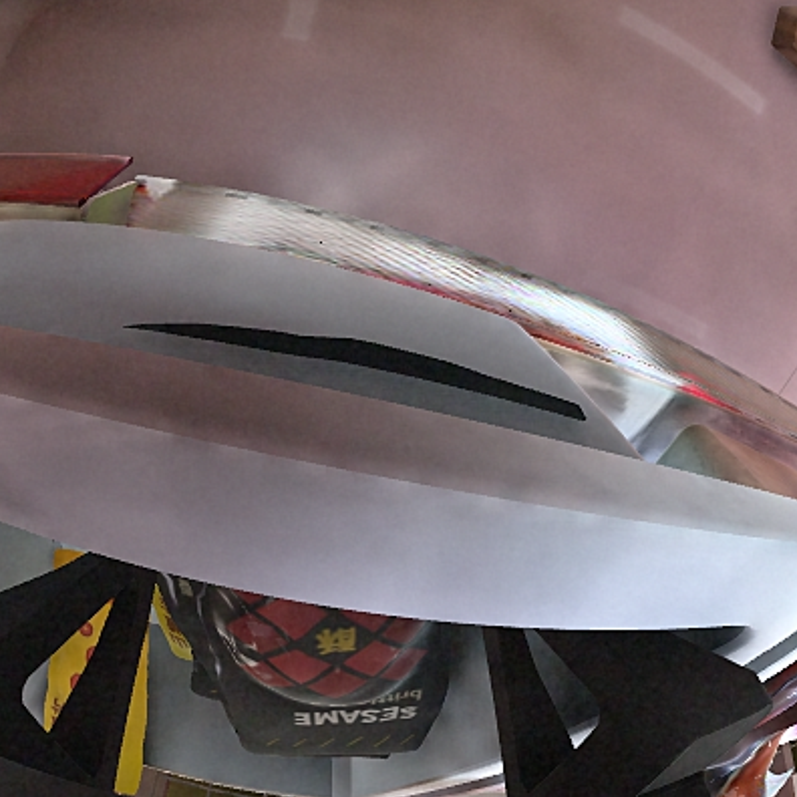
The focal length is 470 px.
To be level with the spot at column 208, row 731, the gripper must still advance 5 cm.
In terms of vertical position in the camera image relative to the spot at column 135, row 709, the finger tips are further up.
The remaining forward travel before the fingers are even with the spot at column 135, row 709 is 5 cm.
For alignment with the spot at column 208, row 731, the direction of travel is left.
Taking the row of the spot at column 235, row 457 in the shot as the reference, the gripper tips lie below it.
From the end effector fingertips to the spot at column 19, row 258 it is 10 cm.
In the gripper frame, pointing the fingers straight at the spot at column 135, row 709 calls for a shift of 12 cm to the left and 20 cm down.
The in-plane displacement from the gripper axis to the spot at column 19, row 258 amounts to 7 cm to the left and 7 cm up.
